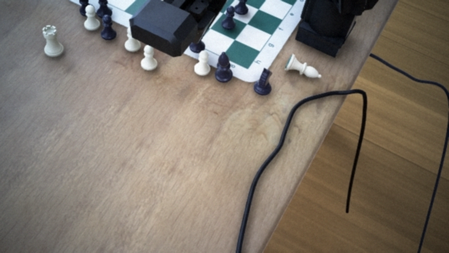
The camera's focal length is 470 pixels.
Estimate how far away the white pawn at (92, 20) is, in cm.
62.0
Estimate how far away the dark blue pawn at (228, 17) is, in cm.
64.6
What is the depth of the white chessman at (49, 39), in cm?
56.1
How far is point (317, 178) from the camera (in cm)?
142.0
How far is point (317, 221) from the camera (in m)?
1.33
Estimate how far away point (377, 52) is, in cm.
178.4
